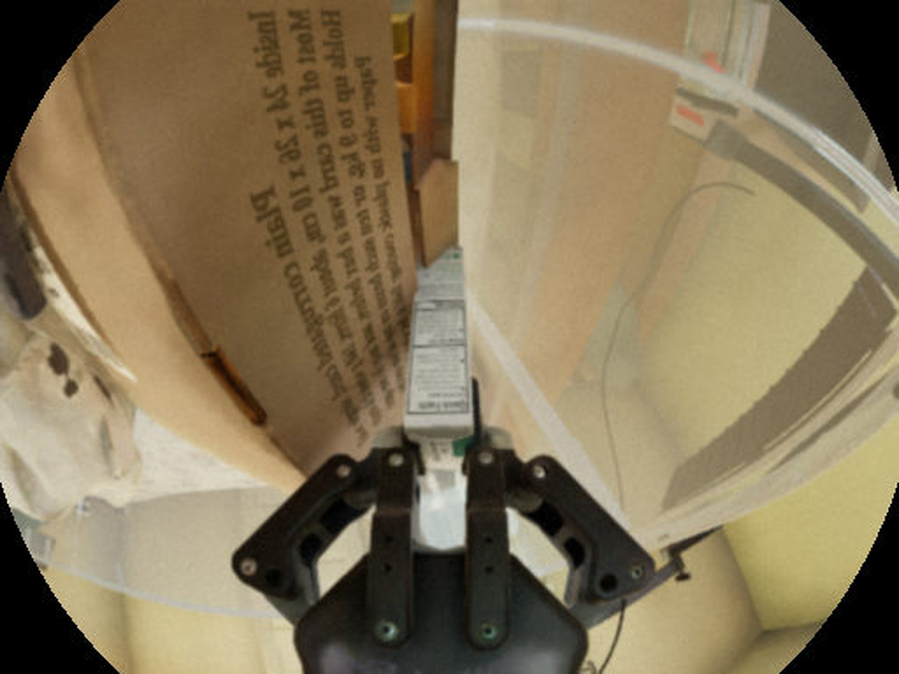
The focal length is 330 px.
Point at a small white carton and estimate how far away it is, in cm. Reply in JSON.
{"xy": [436, 323], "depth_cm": 13.3}
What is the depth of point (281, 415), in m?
0.09
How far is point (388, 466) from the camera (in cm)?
10.0
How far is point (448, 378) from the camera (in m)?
0.12
